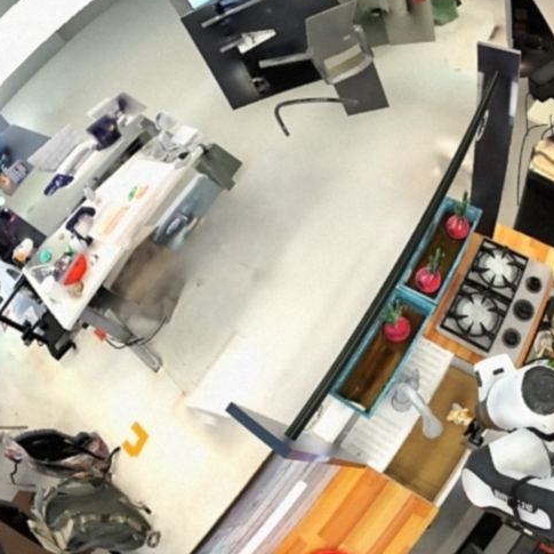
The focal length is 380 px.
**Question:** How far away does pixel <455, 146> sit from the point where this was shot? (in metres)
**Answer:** 1.765 m

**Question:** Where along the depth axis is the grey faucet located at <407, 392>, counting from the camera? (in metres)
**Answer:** 0.617 m

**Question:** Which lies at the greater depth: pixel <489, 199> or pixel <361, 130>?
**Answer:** pixel <361, 130>

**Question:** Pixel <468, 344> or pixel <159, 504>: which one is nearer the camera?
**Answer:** pixel <468, 344>

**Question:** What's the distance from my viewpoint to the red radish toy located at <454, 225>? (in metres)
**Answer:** 0.785 m

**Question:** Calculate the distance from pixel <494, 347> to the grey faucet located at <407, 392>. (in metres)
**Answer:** 0.317 m

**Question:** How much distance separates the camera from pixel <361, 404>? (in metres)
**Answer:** 0.703 m

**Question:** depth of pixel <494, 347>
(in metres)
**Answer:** 0.769 m

